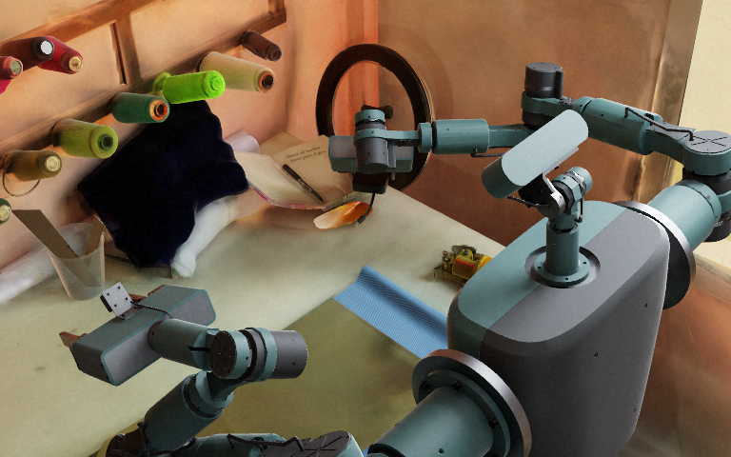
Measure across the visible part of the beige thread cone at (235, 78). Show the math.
Actual span ≈ 6.0 cm
Edges: (233, 90), (241, 59)
Apparent span = √((241 - 233)² + (90 - 59)²) = 32 px
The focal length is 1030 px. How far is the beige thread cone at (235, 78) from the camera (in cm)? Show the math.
Distance from the camera = focal length · actual span / apparent span = 1030 · 6.0 / 32 = 193.1 cm
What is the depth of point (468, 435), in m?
1.15
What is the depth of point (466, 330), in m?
1.19
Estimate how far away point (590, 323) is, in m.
1.18
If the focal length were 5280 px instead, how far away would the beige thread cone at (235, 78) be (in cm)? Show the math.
Distance from the camera = focal length · actual span / apparent span = 5280 · 6.0 / 32 = 990.0 cm
